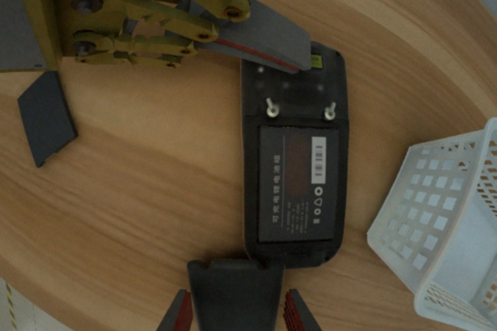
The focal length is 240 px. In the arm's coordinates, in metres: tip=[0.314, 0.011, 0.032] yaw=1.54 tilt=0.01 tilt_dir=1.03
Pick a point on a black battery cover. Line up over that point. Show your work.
Black battery cover: pixel (230, 298)
Where the gripper would land: (237, 297)
Gap right in the image ~ -0.005 m
Gap up in the image ~ -0.002 m
Image right, in the arm's axes = (cos(yaw), sin(yaw)) = (cos(1.54), sin(1.54)) = (0.031, 1.000)
Image up, in the arm's axes = (-sin(yaw), cos(yaw)) = (-1.000, 0.031)
Move = gap right * image right + gap up * image up = -0.005 * (0.031, 1.000) + (-0.002) * (-1.000, 0.031) = (0.002, -0.005) m
Goal = tip + move = (0.314, 0.011) + (0.002, -0.005) = (0.316, 0.006) m
Distance to move = sqrt(0.002**2 + (-0.005)**2) = 0.005 m
Already lined up (within 0.02 m)? 0.005 < 0.02, so yes
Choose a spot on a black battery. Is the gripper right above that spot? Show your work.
Black battery: pixel (288, 159)
Where the gripper would land: (237, 297)
Gap right in the image ~ 0.031 m
Gap up in the image ~ 0.093 m
Image right, in the arm's axes = (cos(yaw), sin(yaw)) = (cos(1.54), sin(1.54)) = (0.031, 1.000)
Image up, in the arm's axes = (-sin(yaw), cos(yaw)) = (-1.000, 0.031)
Move = gap right * image right + gap up * image up = 0.031 * (0.031, 1.000) + 0.093 * (-1.000, 0.031) = (-0.092, 0.034) m
Goal = tip + move = (0.314, 0.011) + (-0.092, 0.034) = (0.222, 0.045) m
Distance to move = sqrt((-0.092)**2 + 0.034**2) = 0.098 m
Lined up (within 0.02 m)? 0.098 >= 0.02, so no
